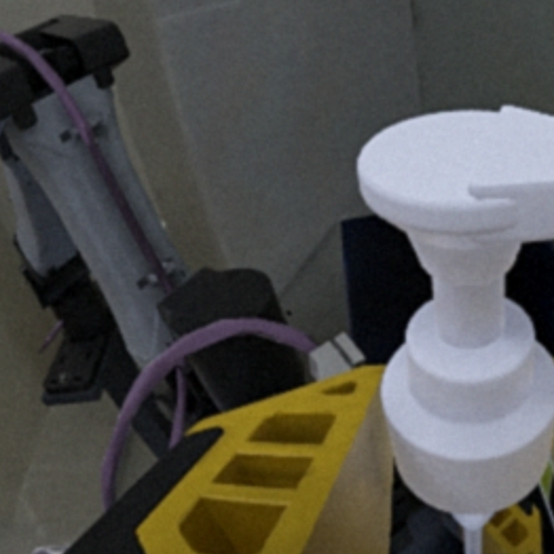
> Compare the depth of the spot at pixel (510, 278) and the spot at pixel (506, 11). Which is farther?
the spot at pixel (510, 278)
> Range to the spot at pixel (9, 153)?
33.3 cm
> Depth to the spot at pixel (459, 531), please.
23.5 cm
